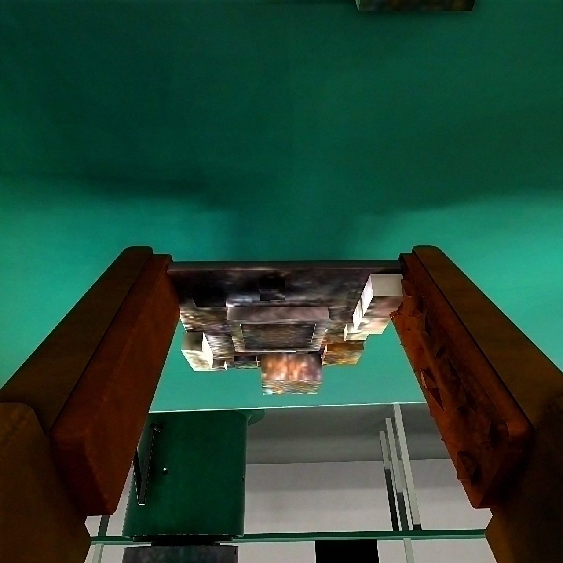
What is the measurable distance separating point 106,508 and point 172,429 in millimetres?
329

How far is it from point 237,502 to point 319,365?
0.973 feet

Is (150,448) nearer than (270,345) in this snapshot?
No

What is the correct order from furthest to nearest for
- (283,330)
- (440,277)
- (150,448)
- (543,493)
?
1. (150,448)
2. (283,330)
3. (440,277)
4. (543,493)

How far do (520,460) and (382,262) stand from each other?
32 millimetres

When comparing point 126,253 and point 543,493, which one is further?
point 126,253

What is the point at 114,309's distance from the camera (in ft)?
0.160

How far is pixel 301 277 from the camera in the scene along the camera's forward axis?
62 millimetres

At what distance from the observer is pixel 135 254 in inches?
2.41

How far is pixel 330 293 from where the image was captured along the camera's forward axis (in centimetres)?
6.7

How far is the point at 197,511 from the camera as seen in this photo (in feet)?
1.014

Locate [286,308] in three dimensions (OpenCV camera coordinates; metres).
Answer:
(0.001, 0.005, 0.072)

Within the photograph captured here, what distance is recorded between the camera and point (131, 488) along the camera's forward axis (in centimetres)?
33.7

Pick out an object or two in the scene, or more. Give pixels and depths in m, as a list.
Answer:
- circuit board (322, 296): 0.068 m

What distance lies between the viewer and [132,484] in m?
0.339

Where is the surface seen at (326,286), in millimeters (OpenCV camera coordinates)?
(7, 1, 65)

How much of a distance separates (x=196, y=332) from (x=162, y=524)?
0.948 ft

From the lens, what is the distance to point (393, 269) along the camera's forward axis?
0.199 ft
